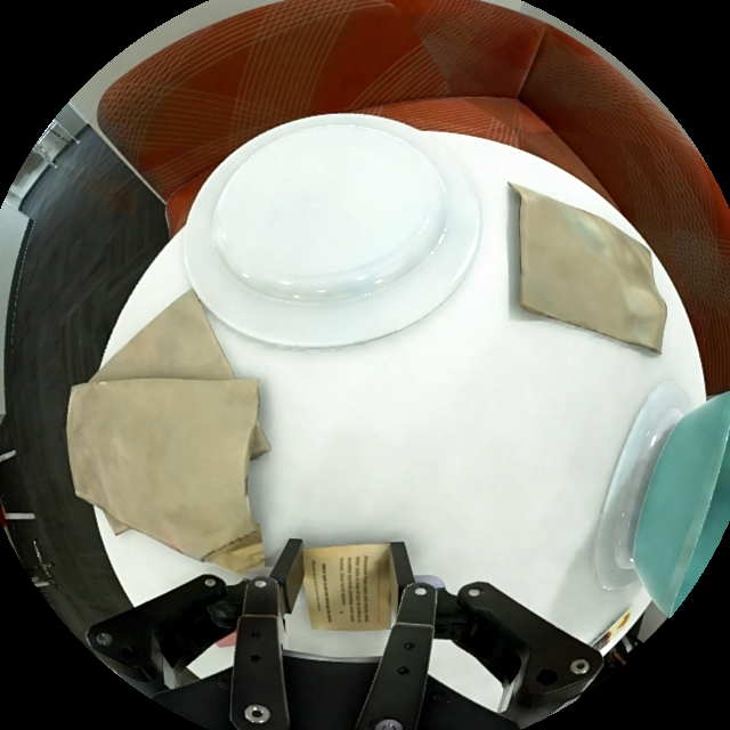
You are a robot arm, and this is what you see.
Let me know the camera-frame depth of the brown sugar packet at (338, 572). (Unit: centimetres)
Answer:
10.7
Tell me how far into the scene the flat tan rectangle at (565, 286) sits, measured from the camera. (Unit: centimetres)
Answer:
12.8
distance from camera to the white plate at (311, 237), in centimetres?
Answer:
12.6
